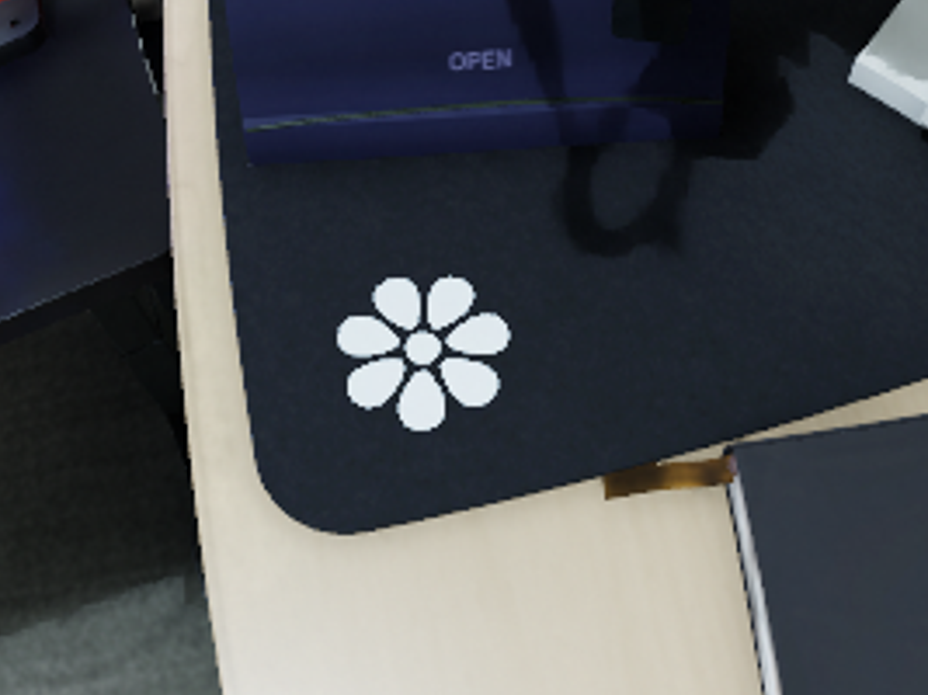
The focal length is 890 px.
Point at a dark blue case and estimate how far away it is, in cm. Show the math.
Pixel: (467, 57)
Edges: (237, 75), (726, 45)
Apparent size = √((726 - 237)² + (75 - 45)²) = 490 px
Real size ≈ 16.4 cm
Distance = focal length · real size / apparent size = 890 · 16.4 / 490 = 29.8 cm
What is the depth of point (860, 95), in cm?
31.3
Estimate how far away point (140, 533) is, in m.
0.985
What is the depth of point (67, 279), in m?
0.323
